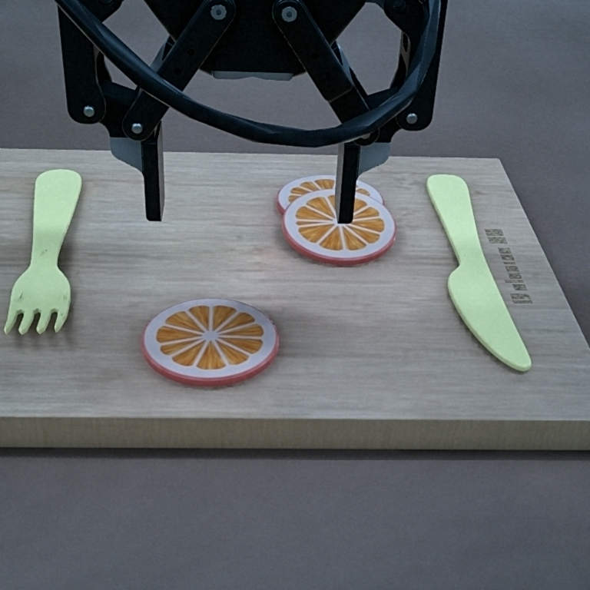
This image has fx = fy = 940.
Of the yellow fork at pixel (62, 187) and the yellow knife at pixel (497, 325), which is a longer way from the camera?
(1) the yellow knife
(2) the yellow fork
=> (2)
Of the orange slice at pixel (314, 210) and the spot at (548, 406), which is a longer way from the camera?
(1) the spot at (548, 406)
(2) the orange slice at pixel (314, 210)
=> (2)
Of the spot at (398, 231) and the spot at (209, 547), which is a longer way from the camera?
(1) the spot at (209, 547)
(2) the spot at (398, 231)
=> (2)
